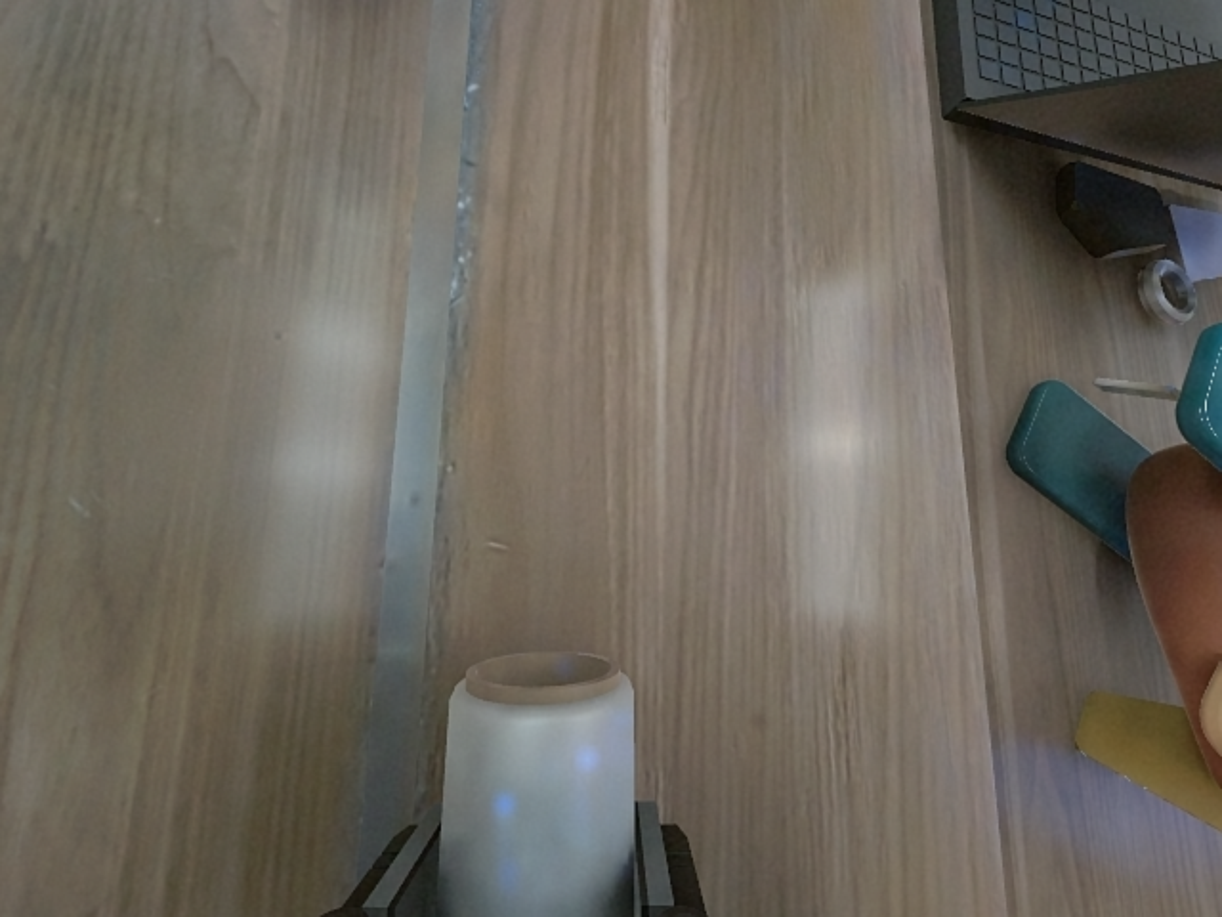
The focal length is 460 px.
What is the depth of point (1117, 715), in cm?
26.6
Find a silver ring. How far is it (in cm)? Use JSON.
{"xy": [1154, 270], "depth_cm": 34.4}
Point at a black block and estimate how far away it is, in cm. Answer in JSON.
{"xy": [1098, 207], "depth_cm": 33.8}
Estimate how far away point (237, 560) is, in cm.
16.3
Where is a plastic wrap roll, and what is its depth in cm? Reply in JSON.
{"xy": [512, 851], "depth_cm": 9.4}
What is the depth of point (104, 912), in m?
0.141
